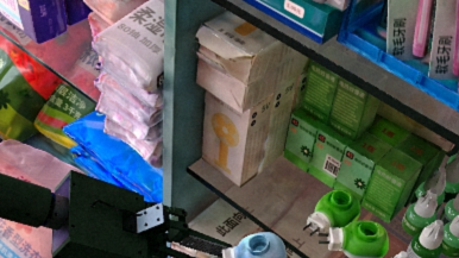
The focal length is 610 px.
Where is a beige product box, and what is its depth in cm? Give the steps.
Position in the image: (224, 127)
Edges: (203, 137), (267, 140)
Apparent size = sqrt((267 - 203)^2 + (140 - 137)^2) = 64 px
Actual size ≈ 9.1 cm
Distance from the camera = focal length * actual size / apparent size = 610 * 9.1 / 64 = 86.7 cm
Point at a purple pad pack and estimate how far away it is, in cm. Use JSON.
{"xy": [8, 0], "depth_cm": 100.9}
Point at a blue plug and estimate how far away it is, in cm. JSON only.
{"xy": [251, 253], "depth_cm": 75.7}
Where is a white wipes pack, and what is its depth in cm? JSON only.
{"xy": [139, 39], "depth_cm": 76.1}
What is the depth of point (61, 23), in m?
1.040
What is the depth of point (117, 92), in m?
0.819
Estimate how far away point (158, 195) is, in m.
1.017
